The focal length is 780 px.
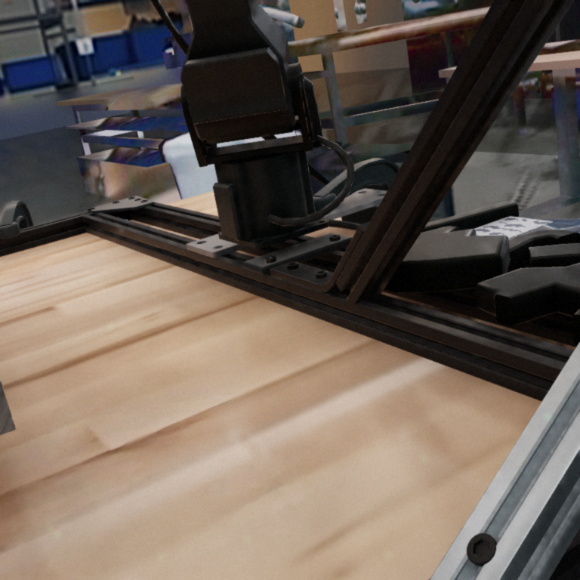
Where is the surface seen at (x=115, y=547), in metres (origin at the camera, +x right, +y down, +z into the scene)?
(-0.068, 0.100, 0.303)

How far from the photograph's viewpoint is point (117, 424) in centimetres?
40.6

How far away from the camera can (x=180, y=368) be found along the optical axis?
463 mm

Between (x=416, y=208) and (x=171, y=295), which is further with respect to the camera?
(x=171, y=295)

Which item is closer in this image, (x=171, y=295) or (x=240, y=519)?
(x=240, y=519)

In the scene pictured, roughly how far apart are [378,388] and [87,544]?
0.524 ft

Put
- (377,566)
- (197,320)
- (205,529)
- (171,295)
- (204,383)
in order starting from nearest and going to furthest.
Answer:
(377,566), (205,529), (204,383), (197,320), (171,295)

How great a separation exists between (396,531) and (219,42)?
1.118ft

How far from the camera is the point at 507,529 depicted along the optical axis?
217 millimetres

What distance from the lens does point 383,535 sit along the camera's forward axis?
0.282 meters

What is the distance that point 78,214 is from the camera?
2.930 feet

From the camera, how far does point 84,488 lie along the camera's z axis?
13.77 inches

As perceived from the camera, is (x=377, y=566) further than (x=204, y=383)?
No

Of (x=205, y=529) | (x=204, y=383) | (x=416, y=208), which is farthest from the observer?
(x=204, y=383)

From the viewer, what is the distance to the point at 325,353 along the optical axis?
1.466 ft

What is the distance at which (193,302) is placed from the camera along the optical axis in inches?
22.77

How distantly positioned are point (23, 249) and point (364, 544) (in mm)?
671

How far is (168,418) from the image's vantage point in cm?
40.3

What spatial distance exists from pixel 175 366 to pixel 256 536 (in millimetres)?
187

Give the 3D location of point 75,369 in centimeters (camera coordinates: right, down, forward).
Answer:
(-13.4, 5.0, 49.0)

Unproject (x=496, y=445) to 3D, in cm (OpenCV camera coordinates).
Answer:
(8.6, 6.5, 32.6)

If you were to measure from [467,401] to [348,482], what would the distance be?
0.080 meters

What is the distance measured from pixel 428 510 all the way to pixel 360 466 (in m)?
0.044
